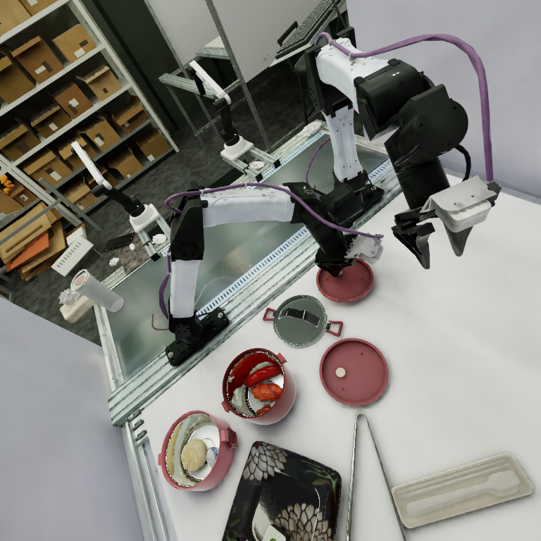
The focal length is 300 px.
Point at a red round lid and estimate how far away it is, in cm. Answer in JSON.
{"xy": [344, 363], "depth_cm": 67.1}
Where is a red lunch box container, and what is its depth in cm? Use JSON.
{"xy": [234, 401], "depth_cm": 64.8}
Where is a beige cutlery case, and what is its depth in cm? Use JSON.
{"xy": [465, 484], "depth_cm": 47.2}
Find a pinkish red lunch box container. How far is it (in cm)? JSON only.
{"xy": [205, 428], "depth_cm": 69.7}
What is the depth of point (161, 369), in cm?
85.3
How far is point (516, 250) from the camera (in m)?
0.679
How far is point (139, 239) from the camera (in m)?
1.282
